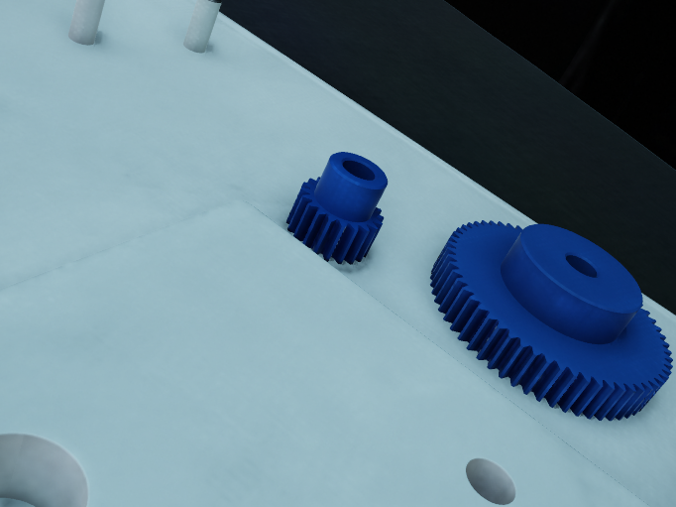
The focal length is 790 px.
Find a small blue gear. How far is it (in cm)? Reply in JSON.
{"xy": [340, 233], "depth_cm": 18.5}
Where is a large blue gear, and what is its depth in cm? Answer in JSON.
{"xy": [569, 294], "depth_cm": 18.0}
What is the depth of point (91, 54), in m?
0.23
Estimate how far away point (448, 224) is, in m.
0.23
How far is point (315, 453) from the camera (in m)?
0.12
